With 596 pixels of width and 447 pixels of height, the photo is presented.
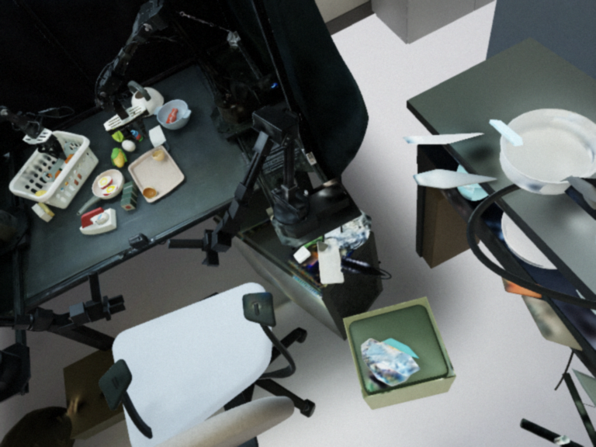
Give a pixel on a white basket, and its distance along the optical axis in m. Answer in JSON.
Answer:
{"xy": [37, 158], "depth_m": 1.489}

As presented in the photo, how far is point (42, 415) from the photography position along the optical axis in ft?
5.858

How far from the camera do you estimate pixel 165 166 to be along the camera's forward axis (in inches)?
57.24

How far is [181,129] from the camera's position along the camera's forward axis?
5.032ft

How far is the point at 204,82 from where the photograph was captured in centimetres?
164.0

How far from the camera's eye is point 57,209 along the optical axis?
4.854 feet

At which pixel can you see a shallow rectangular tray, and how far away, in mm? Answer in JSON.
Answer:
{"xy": [153, 170], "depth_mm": 1457}

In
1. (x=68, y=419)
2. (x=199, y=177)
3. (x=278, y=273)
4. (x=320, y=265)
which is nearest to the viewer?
(x=320, y=265)

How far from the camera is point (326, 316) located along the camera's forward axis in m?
1.530

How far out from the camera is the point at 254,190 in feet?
4.315

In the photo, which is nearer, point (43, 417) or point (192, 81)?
point (192, 81)

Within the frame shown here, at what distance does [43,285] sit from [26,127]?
20.06 inches

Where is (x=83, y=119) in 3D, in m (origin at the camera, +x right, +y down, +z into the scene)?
(-0.882, -0.429, 1.697)

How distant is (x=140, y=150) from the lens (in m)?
1.530

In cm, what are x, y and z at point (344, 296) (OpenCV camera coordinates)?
(16.1, 25.3, 144.0)

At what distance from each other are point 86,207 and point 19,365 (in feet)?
1.693

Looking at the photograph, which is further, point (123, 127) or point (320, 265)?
point (123, 127)

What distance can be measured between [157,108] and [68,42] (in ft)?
1.236

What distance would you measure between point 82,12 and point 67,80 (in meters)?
0.275
